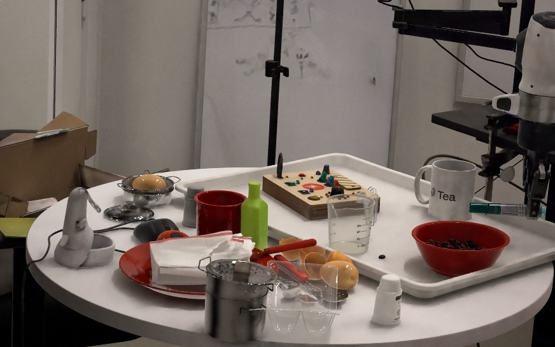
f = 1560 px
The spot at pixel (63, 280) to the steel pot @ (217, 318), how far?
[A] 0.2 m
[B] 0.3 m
[B]

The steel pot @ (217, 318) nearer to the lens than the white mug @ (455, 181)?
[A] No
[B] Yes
[B]

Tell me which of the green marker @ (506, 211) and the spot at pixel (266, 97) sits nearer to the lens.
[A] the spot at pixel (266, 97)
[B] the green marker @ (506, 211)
[B]

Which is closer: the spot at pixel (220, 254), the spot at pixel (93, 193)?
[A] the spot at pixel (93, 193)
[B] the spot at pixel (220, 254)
[B]

